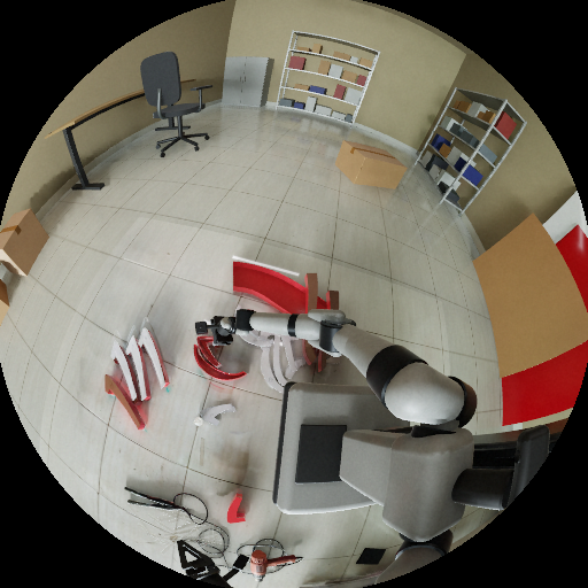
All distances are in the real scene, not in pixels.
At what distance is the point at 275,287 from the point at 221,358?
0.413 m

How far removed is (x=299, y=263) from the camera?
1.091 meters

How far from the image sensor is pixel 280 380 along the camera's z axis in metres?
0.778

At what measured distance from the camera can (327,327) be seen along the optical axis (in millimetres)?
451

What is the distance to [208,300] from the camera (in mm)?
890

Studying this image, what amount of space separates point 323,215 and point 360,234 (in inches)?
11.17

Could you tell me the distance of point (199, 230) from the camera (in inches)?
42.62

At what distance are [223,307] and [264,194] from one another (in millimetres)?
899

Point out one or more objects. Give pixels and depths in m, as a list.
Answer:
- large red letter (268, 285): 0.985 m
- curved red letter shell (215, 374): 0.737 m
- white crescent template (263, 363): 0.800 m

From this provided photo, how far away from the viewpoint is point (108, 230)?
96.1cm

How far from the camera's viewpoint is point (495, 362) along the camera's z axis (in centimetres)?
103.6

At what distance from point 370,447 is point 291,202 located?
1.410m

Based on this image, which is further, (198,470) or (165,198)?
(165,198)

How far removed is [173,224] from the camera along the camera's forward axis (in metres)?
1.073

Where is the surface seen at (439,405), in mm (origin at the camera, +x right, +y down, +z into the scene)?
(190, 146, 197)

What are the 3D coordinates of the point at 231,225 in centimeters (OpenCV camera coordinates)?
(-36.8, -40.2, 114.1)

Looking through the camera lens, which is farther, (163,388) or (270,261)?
(270,261)

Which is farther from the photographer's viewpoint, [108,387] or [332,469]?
[108,387]
